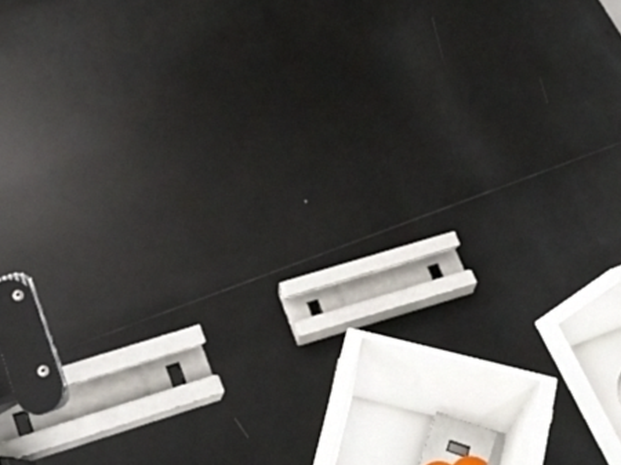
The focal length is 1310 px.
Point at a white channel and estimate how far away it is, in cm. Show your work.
Location: (385, 298)
Edges: (287, 315), (460, 262)
Size in the image = sqrt((460 - 287)^2 + (315 - 262)^2) = 181 px
True size ≈ 15.0 cm
Distance from the camera = focal length * true size / size in the image = 1310 * 15.0 / 181 = 108.6 cm
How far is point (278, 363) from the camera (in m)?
1.032
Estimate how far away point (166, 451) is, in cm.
100.0
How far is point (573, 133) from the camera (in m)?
1.126
